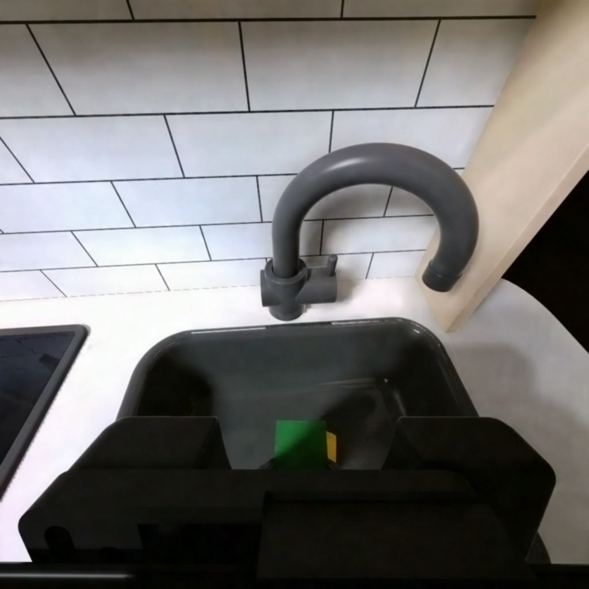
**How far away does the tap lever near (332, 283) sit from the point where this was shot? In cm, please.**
About 21.0 cm from the camera.

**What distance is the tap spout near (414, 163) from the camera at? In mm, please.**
124 mm.

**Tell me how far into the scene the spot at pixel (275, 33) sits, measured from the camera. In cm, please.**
Looks like 12.9 cm.

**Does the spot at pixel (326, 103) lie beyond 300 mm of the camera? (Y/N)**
N

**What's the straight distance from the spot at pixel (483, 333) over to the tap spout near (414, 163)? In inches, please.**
Roughly 6.7 in.

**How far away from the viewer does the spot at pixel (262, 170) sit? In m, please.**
0.178 m, roughly.

